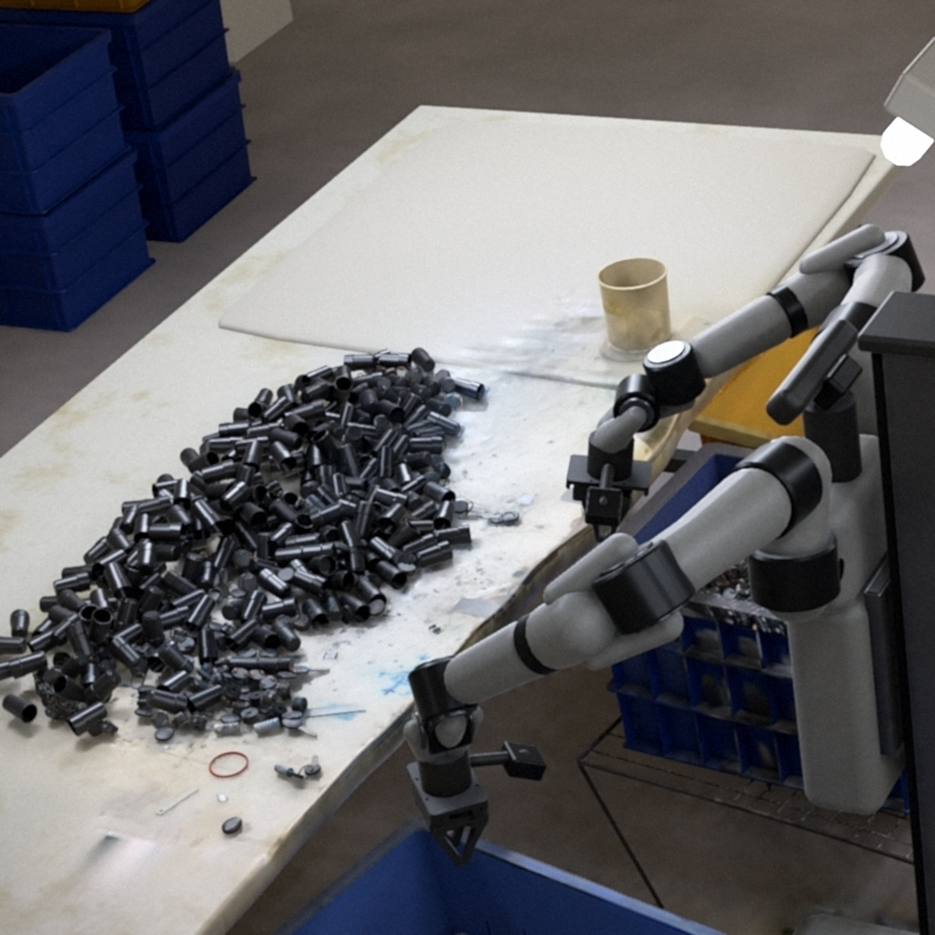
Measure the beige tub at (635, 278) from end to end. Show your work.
Actual size ~ 14.0 cm
Edges: (630, 257), (637, 351)
Size in pixels = sqrt((637 - 630)**2 + (351 - 257)**2) = 94 px
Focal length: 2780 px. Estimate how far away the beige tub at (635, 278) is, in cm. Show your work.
Distance = focal length * actual size / size in pixels = 2780 * 14.0 / 94 = 414.0 cm
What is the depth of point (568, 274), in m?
4.192
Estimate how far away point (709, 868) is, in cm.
412.0
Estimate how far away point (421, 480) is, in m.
3.674
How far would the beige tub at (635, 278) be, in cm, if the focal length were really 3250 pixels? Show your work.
Distance = focal length * actual size / size in pixels = 3250 * 14.0 / 94 = 484.0 cm
